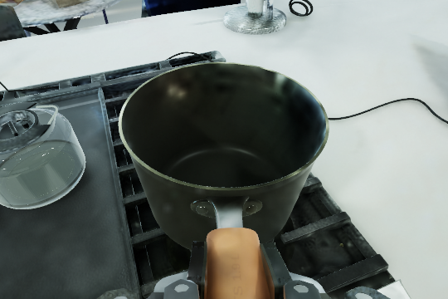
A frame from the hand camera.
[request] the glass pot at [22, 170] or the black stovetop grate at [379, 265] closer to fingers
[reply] the black stovetop grate
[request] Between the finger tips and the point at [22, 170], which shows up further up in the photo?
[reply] the point at [22, 170]
